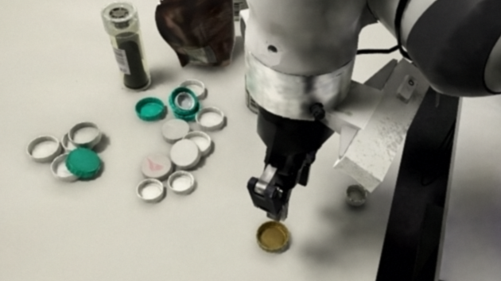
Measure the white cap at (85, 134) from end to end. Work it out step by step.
Physical size ~ 4.1 cm
Edges: (70, 142), (99, 128)
Size in the image = sqrt((99 - 70)**2 + (142 - 128)**2) = 32 px
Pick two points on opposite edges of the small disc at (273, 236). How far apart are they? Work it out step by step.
Physical size ~ 4.2 cm
Edges: (256, 236), (289, 236)
Size in the image = 289 - 256 = 33 px
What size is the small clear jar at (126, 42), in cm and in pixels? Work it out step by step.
Physical size ~ 13.6 cm
Edges: (116, 1), (138, 91)
Size in the image = sqrt((138 - 116)**2 + (91 - 1)**2) = 93 px
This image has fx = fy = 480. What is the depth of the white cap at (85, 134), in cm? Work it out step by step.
Depth = focal length * physical size / size in the image = 480 * 4.1 / 32 = 61.5 cm
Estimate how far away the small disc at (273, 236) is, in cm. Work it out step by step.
Depth = focal length * physical size / size in the image = 480 * 4.2 / 33 = 61.1 cm
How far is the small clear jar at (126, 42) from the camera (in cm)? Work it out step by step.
Depth = focal length * physical size / size in the image = 480 * 13.6 / 93 = 70.2 cm
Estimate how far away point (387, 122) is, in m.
0.39
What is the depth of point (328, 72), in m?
0.35
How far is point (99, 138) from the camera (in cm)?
64.6
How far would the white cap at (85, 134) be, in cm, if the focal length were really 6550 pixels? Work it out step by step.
Depth = focal length * physical size / size in the image = 6550 * 4.1 / 32 = 839.2 cm
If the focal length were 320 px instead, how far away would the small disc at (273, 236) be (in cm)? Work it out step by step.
Depth = focal length * physical size / size in the image = 320 * 4.2 / 33 = 40.7 cm
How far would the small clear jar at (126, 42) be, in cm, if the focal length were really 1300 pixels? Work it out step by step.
Depth = focal length * physical size / size in the image = 1300 * 13.6 / 93 = 190.1 cm
